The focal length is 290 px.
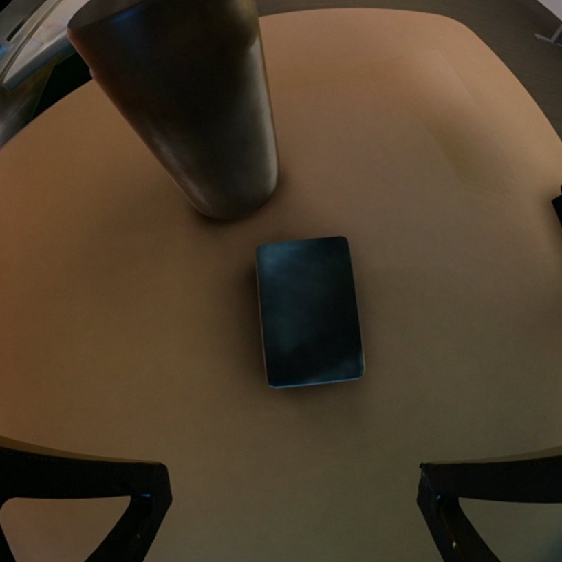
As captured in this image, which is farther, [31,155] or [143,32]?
[31,155]

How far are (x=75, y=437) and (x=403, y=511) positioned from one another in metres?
0.27

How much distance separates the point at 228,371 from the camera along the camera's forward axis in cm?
18.1

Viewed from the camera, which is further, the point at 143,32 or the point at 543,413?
the point at 543,413

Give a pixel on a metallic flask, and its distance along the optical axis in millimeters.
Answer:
(161, 23), 58 millimeters

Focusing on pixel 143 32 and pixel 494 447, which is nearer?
pixel 143 32

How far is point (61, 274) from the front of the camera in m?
0.21

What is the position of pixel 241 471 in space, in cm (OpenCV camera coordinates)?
(-2.9, 12.9, 16.5)

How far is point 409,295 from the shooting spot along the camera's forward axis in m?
0.18

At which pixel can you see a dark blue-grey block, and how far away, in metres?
(316,339), 0.149 metres

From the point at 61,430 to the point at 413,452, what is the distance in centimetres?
29.2

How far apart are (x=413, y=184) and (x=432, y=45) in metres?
0.24

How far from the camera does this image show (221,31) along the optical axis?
7.2 centimetres

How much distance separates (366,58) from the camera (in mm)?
235

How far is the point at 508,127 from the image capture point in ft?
0.68

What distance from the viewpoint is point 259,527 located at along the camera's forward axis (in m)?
0.15

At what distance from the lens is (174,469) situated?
0.17 m

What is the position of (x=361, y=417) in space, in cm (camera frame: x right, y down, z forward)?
(5.2, 8.8, 16.7)

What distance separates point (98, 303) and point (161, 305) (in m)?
0.06
